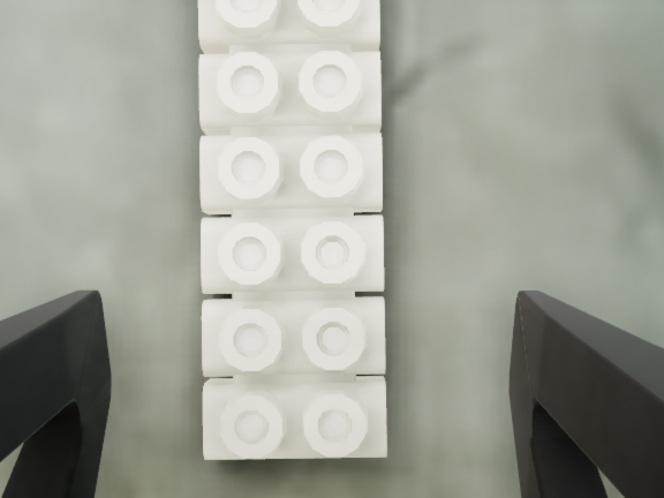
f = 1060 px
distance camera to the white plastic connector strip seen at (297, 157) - 5.4 inches
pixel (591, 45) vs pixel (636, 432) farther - Pixel (591, 45)
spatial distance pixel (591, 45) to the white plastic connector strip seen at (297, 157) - 1.8 inches
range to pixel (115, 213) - 5.8 inches
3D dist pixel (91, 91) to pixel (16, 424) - 2.6 inches
